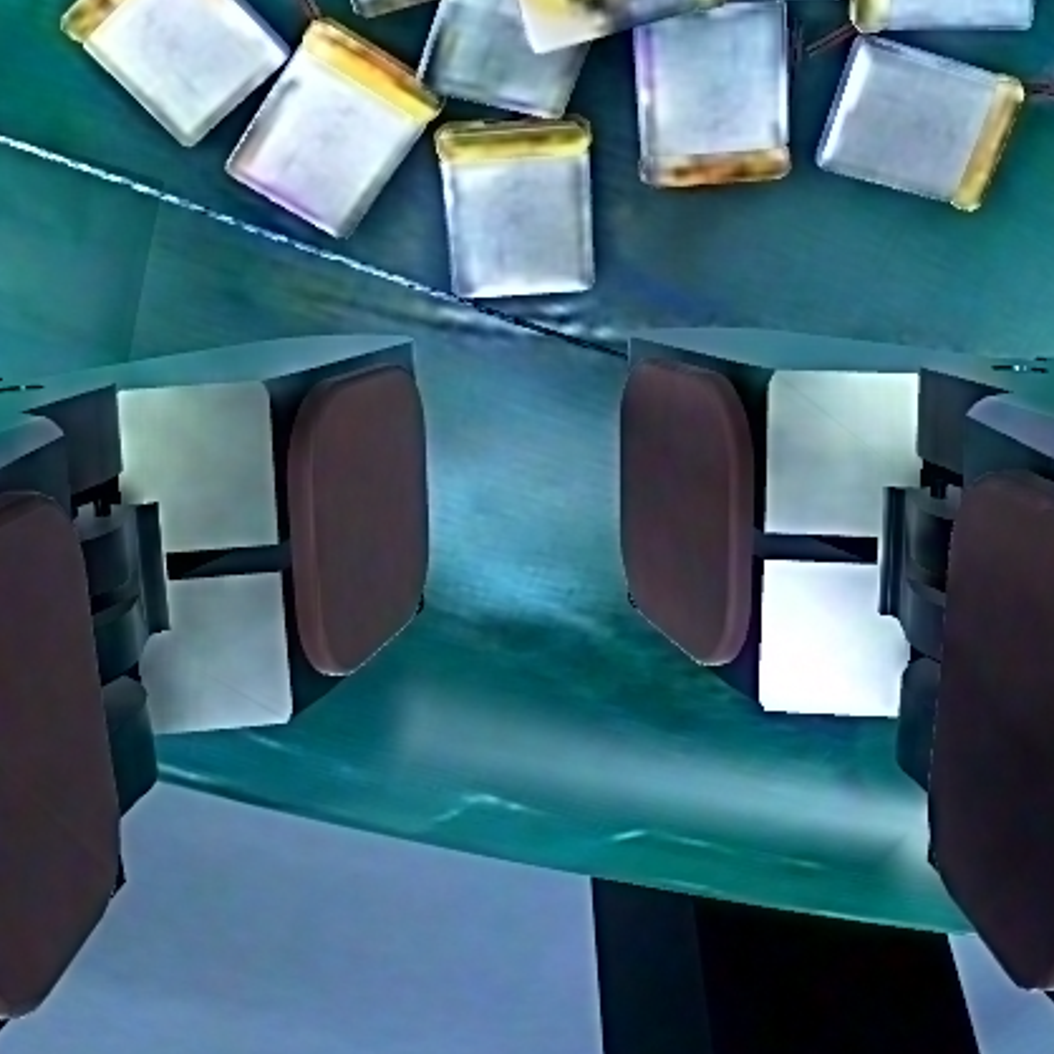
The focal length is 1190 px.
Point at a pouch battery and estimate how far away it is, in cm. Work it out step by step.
Pixel: (518, 205)
Edge pixels: (443, 209), (589, 200)
Span in pixels = √((589 − 443)² + (209 − 200)²) = 146 px
Physical span ≈ 1.9 cm
Distance = focal length × physical span / span in pixels = 1190 × 1.9 / 146 = 15.5 cm
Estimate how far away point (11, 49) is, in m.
0.14
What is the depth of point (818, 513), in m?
0.11
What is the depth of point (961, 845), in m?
0.07
